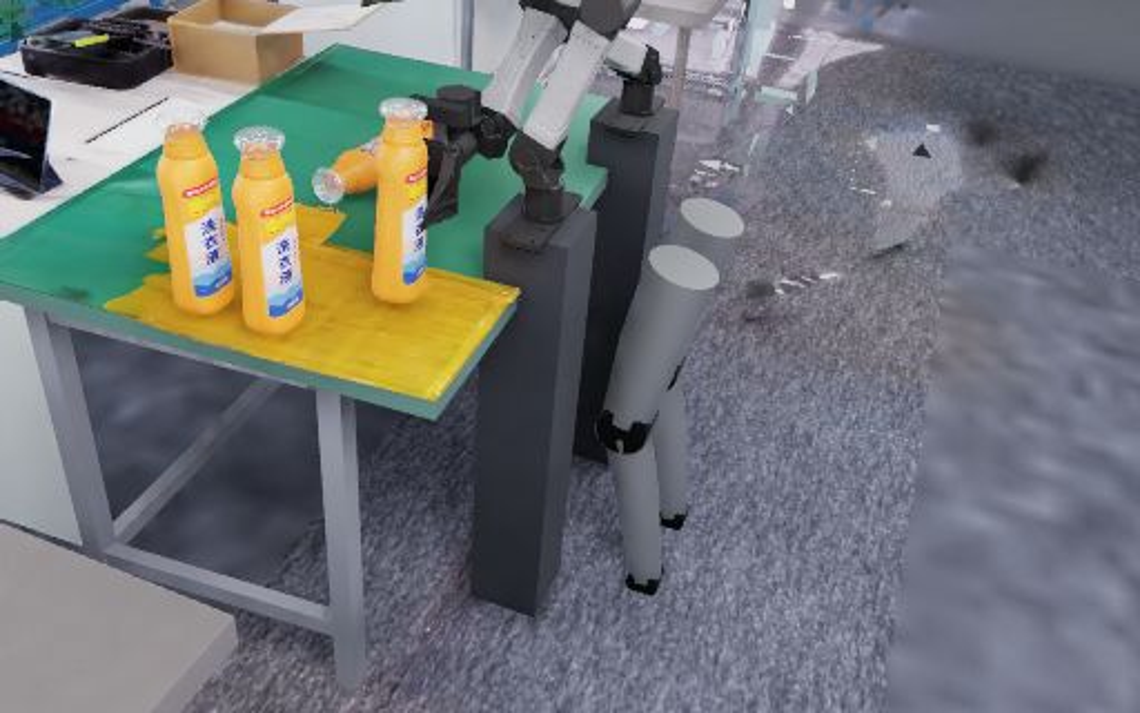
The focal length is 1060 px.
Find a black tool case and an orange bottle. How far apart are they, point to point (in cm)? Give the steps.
Black tool case: pixel (85, 59), depth ~ 220.9 cm
Orange bottle: pixel (390, 250), depth ~ 152.0 cm
Gap in the image plane ~ 88.6 cm
Depth gap = 220.9 - 152.0 = 68.9 cm
Distance = sqrt(gap in the image plane**2 + depth gap**2) = sqrt(88.6**2 + 68.9**2) = 112.2 cm
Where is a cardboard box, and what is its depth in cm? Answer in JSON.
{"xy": [228, 54], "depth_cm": 228.8}
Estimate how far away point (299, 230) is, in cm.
178.5
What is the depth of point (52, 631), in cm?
103.0
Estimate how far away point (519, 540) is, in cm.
199.1
